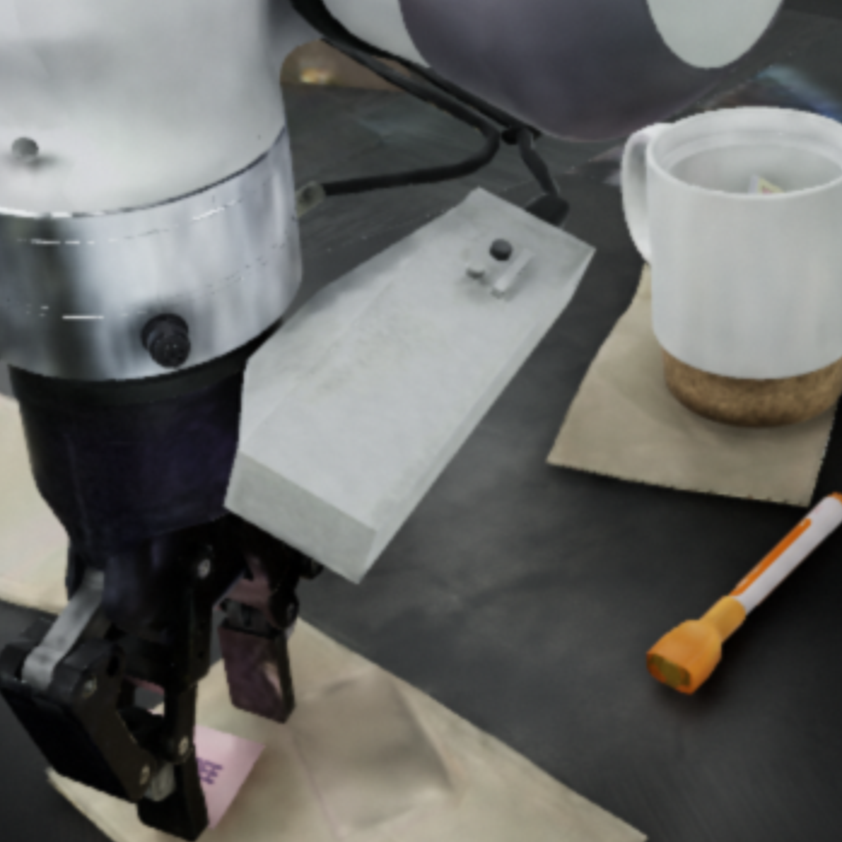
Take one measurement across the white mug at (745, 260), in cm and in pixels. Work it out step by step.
True size ≈ 13.6 cm
Edge pixels: (745, 108), (745, 426)
Size in pixels = 426 − 108 = 318 px
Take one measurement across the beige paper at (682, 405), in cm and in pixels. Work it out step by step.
True size ≈ 11.1 cm
Edge pixels: (593, 361), (817, 473)
Size in pixels = √((817 − 593)² + (473 − 361)²) = 250 px
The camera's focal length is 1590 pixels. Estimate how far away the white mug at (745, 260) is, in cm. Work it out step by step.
Distance = focal length × true size / size in pixels = 1590 × 13.6 / 318 = 68.0 cm
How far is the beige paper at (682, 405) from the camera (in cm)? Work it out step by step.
Distance = focal length × true size / size in pixels = 1590 × 11.1 / 250 = 70.6 cm
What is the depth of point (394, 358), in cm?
38.5
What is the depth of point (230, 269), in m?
0.39
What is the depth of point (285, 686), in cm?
52.1
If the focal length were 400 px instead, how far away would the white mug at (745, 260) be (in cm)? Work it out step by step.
Distance = focal length × true size / size in pixels = 400 × 13.6 / 318 = 17.1 cm
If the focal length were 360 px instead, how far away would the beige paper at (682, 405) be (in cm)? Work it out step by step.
Distance = focal length × true size / size in pixels = 360 × 11.1 / 250 = 16.0 cm
